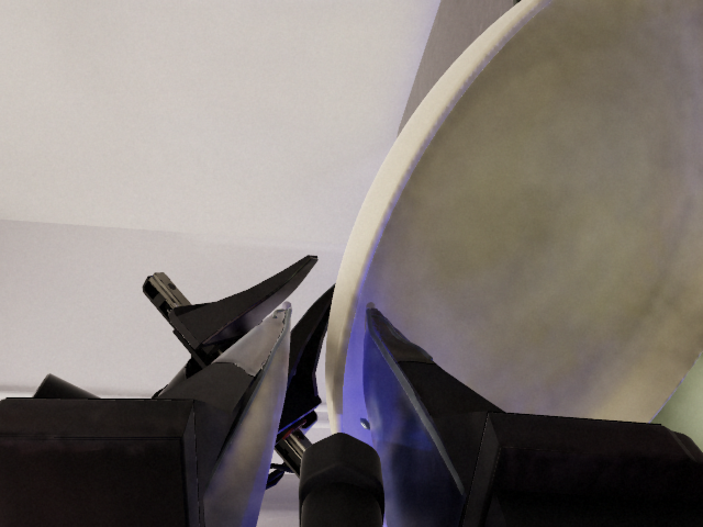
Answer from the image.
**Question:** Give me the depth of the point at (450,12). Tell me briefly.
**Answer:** 75.7 cm, roughly.

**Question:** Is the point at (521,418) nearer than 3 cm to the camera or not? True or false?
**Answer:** false

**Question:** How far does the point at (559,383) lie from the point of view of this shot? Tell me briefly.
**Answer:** Roughly 22.3 cm.

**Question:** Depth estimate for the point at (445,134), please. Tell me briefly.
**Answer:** 13.6 cm from the camera.

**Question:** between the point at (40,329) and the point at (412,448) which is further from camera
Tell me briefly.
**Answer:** The point at (40,329) is the farther one.

